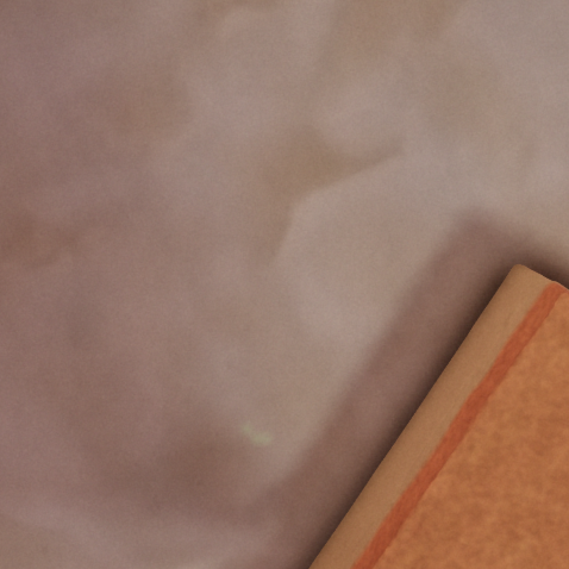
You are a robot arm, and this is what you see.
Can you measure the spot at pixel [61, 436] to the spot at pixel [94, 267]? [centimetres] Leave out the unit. 3
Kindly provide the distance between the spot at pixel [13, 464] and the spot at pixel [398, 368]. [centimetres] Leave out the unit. 6
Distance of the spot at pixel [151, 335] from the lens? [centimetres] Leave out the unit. 11
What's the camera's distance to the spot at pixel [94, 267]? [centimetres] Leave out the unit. 11
